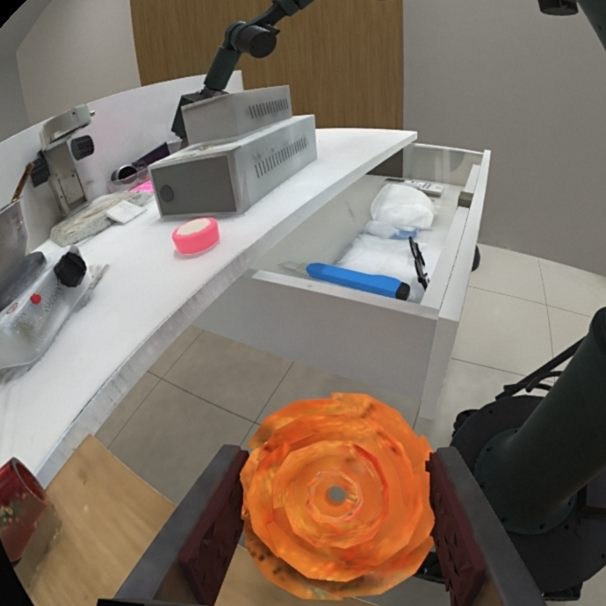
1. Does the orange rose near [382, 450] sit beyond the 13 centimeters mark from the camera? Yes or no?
No.
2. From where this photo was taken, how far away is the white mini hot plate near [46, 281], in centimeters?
Around 23.0 centimeters.
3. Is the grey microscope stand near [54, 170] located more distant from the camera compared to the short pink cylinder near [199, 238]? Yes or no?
Yes.
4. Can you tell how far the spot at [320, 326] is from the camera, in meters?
That's 0.297 meters.
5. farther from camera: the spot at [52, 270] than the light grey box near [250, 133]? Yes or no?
No.
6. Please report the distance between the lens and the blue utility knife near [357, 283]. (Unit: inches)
It's about 16.7 inches away.
